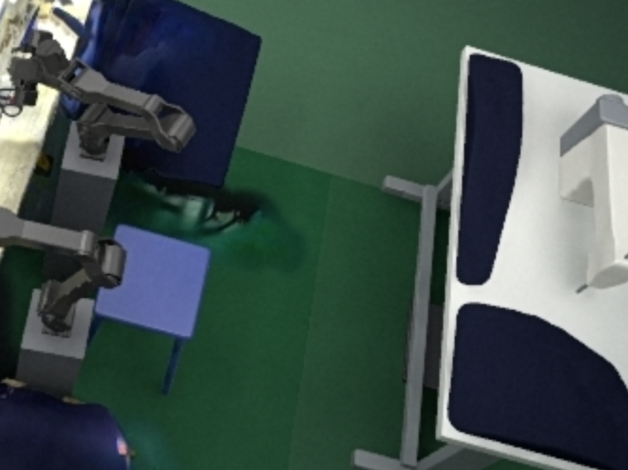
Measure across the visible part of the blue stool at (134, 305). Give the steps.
Real span ~ 27.0 cm
Edges: (96, 295), (196, 323)
Span in pixels = sqrt((196 - 96)**2 + (323 - 295)**2) = 104 px
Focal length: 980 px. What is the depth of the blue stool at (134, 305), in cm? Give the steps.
Depth = focal length * real span / span in pixels = 980 * 27.0 / 104 = 254.4 cm
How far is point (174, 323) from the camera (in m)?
2.54
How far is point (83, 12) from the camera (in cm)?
267.2
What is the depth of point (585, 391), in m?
2.33
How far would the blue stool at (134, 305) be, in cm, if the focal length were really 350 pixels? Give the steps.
Depth = focal length * real span / span in pixels = 350 * 27.0 / 104 = 90.9 cm
